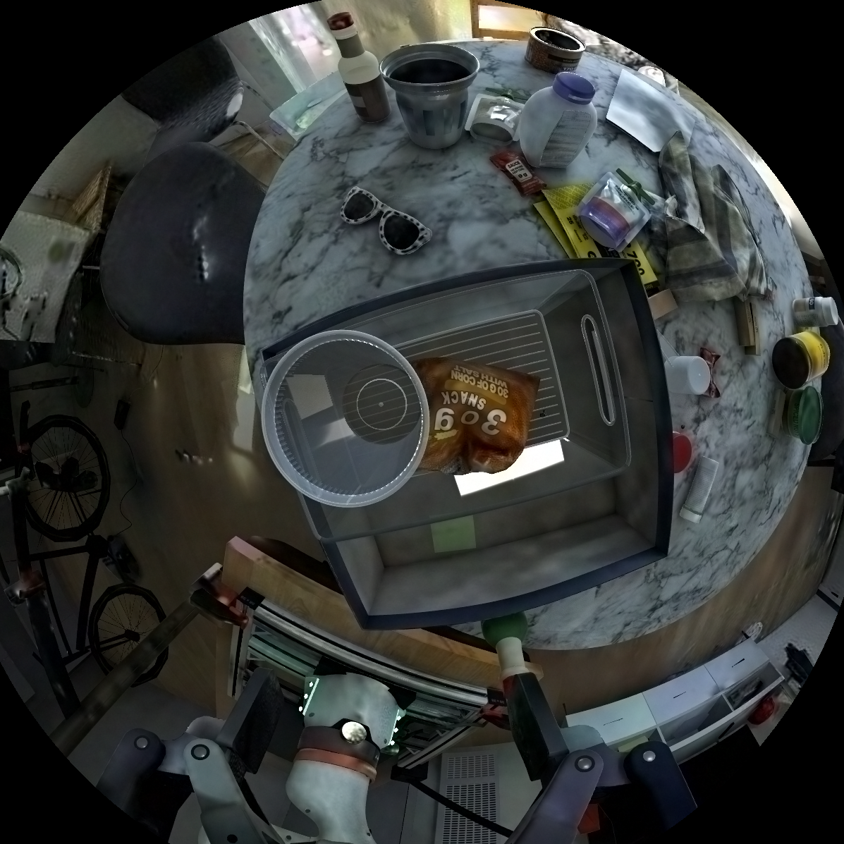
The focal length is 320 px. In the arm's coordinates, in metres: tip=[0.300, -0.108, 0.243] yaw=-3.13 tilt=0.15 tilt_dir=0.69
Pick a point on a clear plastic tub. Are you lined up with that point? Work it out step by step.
Clear plastic tub: at (309, 405)
Spot straight below the gripper: (430, 477)
Offset right in the picture: about -0.101 m
Offset up in the picture: about 0.086 m
Picture right, in the arm's axes = (cos(yaw), sin(yaw)) = (cos(-3.13), sin(-3.13)) = (-1.000, -0.012)
Picture up, in the arm's axes = (-sin(yaw), cos(yaw)) = (0.012, -1.000)
Move = offset right * picture right + offset up * picture up = -0.101 * (-1.000, -0.012) + 0.086 * (0.012, -1.000) = (0.102, -0.085) m
Goal = tip + move = (0.300, -0.108) + (0.102, -0.085) = (0.402, -0.193) m
Length of the move = sqrt(0.102^2 + (-0.085)^2) = 0.133 m
Lined up (within 0.02 m)? 0.133 >= 0.02, so no
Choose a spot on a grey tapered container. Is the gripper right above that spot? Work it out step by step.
Grey tapered container: at (441, 118)
Spot straight below the gripper: (430, 477)
Offset right in the picture: about 0.017 m
Offset up in the picture: about 0.399 m
Picture right, in the arm's axes = (cos(yaw), sin(yaw)) = (cos(-3.13), sin(-3.13)) = (-1.000, -0.012)
Picture up, in the arm's axes = (-sin(yaw), cos(yaw)) = (0.012, -1.000)
Move = offset right * picture right + offset up * picture up = 0.017 * (-1.000, -0.012) + 0.399 * (0.012, -1.000) = (-0.012, -0.399) m
Goal = tip + move = (0.300, -0.108) + (-0.012, -0.399) = (0.288, -0.507) m
Length of the move = sqrt((-0.012)^2 + (-0.399)^2) = 0.399 m
Lined up (within 0.02 m)? 0.399 >= 0.02, so no
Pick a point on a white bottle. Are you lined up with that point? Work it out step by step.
White bottle: at (559, 128)
Spot straight below the gripper: (430, 477)
Offset right in the picture: about 0.135 m
Offset up in the picture: about 0.380 m
Picture right, in the arm's axes = (cos(yaw), sin(yaw)) = (cos(-3.13), sin(-3.13)) = (-1.000, -0.012)
Picture up, in the arm's axes = (-sin(yaw), cos(yaw)) = (0.012, -1.000)
Move = offset right * picture right + offset up * picture up = 0.135 * (-1.000, -0.012) + 0.380 * (0.012, -1.000) = (-0.130, -0.382) m
Goal = tip + move = (0.300, -0.108) + (-0.130, -0.382) = (0.170, -0.490) m
Length of the move = sqrt((-0.130)^2 + (-0.382)^2) = 0.404 m
Lined up (within 0.02 m)? 0.404 >= 0.02, so no
